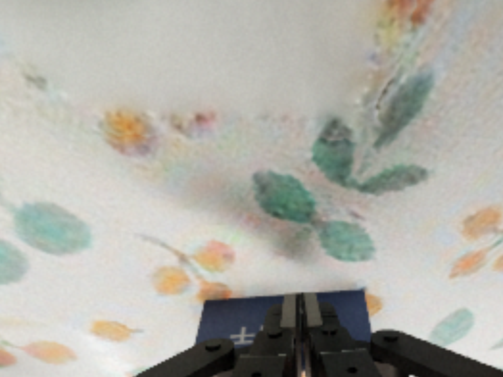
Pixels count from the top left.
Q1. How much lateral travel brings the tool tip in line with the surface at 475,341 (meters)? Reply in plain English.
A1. My estimate is 0.124 metres to the right.

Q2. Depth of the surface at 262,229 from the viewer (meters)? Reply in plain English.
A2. It's about 0.164 metres away.

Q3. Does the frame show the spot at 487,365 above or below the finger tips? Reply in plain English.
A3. The spot at 487,365 appears below the finger tips in the frame.

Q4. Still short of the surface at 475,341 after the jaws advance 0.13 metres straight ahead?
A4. No

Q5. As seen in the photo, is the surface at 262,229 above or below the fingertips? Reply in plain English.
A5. The surface at 262,229 appears above the fingertips in the photo.

